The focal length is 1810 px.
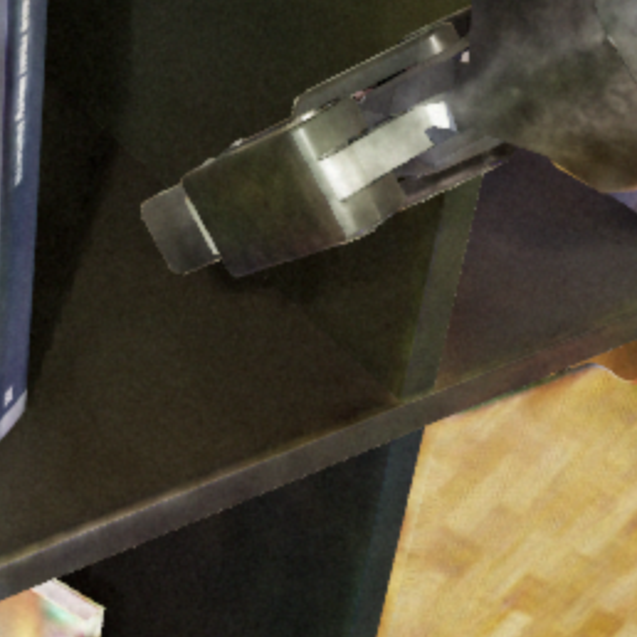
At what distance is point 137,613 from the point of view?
842 mm

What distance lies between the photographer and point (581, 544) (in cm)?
78.4

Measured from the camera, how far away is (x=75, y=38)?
0.735m

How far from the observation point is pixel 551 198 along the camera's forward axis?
0.745 m

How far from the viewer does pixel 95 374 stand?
0.616 m

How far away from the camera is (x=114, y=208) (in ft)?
2.281

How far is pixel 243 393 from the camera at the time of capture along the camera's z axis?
619 millimetres

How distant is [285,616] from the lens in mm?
732

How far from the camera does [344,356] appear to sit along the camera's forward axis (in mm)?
643
